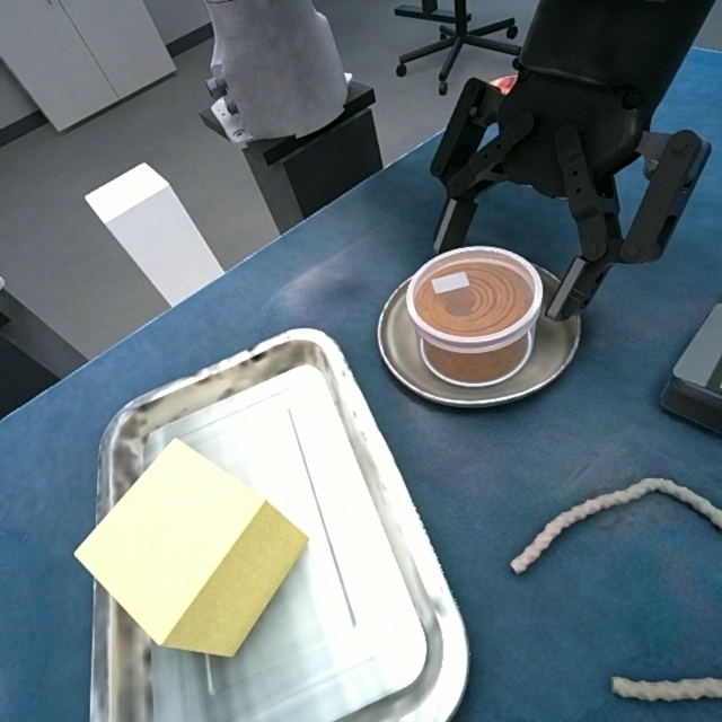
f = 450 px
From the viewpoint of this shot, is the rope at pixel (616, 500) under 20 centimeters away? Write 1 for yes and 0 for no.
=> 0
the pale yellow sponge cube at pixel (203, 533) or the spot at (421, 510) nearer to camera
Tell me briefly.
=> It's the pale yellow sponge cube at pixel (203, 533).
How far does the spot at (138, 715) lie from the point of view of this shot (cm)? Tell me briefly.
=> That's 22.5 centimeters.
